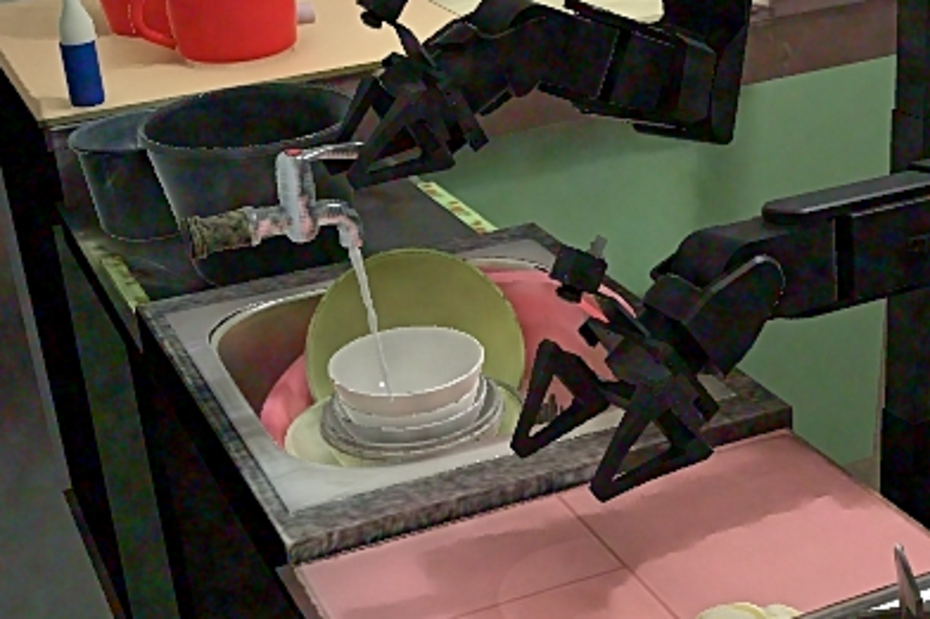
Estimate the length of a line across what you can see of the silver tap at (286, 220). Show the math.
Physical span ~ 13.7 cm
Opposite edges: (180, 228), (357, 215)
Apparent span = sqrt((357 - 180)**2 + (228 - 215)**2) = 177 px
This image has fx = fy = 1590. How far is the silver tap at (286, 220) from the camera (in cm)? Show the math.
Depth = focal length * physical span / apparent span = 1590 * 13.7 / 177 = 123.1 cm
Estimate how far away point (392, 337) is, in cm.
141.7
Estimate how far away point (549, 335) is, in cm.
153.6
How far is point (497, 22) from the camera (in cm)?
122.1
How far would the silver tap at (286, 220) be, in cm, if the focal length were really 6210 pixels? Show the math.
Depth = focal length * physical span / apparent span = 6210 * 13.7 / 177 = 480.7 cm
